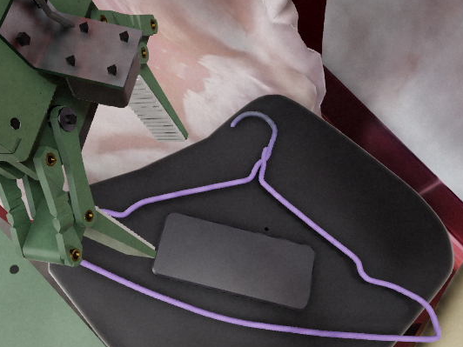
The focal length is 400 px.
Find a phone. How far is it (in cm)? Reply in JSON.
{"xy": [247, 250], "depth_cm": 41.4}
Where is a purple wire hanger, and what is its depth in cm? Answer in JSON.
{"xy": [264, 183], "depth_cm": 43.1}
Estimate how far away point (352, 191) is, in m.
0.455
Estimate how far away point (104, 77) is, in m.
0.150
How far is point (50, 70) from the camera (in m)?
0.150
